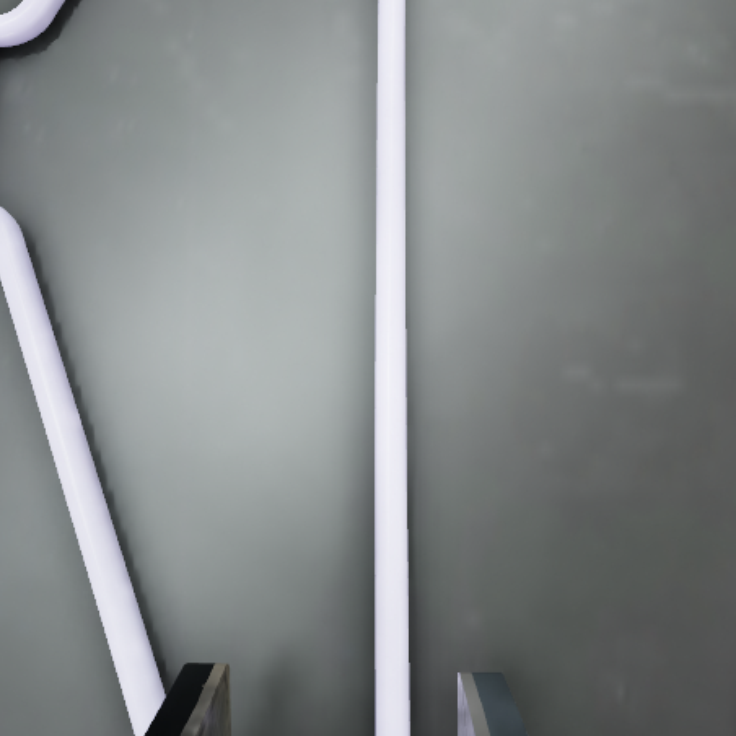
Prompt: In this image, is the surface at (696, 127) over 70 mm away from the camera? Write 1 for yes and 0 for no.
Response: 1

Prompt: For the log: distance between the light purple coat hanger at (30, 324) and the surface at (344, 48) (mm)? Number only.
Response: 103

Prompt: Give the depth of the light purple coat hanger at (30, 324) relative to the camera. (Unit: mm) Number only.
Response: 122

